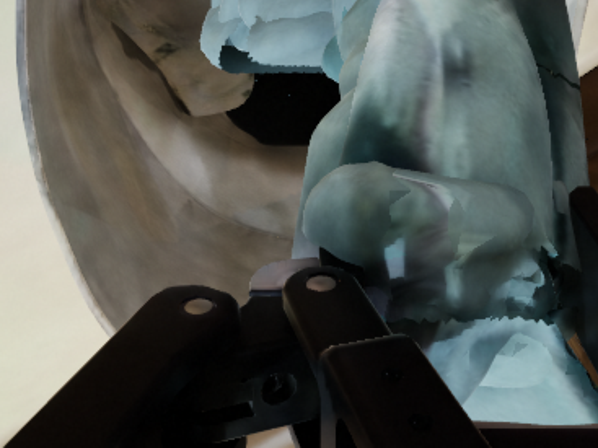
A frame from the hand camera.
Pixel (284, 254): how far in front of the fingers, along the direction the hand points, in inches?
14.6
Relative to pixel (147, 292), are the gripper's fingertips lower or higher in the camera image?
higher
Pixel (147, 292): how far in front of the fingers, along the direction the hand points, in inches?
9.5
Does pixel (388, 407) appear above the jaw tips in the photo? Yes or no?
no
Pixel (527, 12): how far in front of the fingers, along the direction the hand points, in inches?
0.9
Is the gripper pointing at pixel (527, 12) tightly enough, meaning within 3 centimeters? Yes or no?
no
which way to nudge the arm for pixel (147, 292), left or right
left
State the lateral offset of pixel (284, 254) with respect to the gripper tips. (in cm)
left by 4.8
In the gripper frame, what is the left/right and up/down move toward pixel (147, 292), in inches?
left by 4.7; down by 6.2
